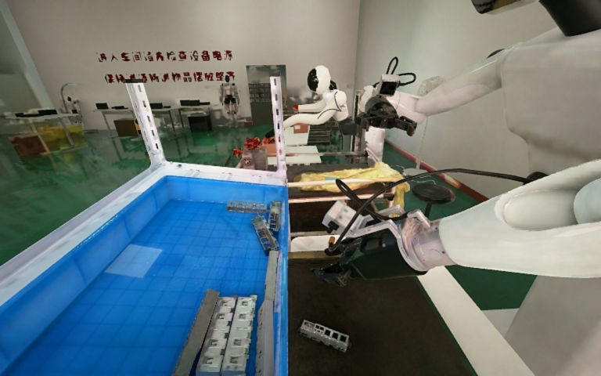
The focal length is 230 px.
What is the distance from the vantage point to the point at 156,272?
0.444 m

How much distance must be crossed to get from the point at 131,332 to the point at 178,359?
0.086m

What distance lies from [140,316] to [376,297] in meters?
0.621

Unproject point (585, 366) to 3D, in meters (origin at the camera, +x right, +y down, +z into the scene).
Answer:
(0.892, 0.557, 0.729)

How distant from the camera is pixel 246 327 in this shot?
356mm

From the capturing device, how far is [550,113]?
0.497 meters

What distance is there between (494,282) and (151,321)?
6.776ft

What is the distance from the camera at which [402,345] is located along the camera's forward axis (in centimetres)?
59.4

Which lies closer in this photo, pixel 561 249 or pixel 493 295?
pixel 561 249

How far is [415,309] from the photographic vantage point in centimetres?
68.6

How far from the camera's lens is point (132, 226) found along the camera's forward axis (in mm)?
514

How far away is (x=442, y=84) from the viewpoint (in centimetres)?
79.3

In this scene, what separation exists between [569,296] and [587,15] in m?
0.811

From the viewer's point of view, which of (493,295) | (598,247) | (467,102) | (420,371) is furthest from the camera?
(493,295)

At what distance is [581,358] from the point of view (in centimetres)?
72.4

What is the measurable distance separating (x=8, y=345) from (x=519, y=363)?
0.992 meters

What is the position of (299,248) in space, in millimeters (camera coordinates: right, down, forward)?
(-5, 261, 1003)

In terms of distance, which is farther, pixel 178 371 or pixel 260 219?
pixel 260 219

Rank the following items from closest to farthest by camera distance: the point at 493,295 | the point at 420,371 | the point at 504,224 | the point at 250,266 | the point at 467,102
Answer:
1. the point at 504,224
2. the point at 250,266
3. the point at 420,371
4. the point at 467,102
5. the point at 493,295

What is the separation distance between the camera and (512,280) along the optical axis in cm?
162.7

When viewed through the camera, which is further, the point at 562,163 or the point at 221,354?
the point at 562,163

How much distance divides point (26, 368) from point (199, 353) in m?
0.202

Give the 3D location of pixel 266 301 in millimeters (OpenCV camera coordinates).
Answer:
(-56, 186, 380)
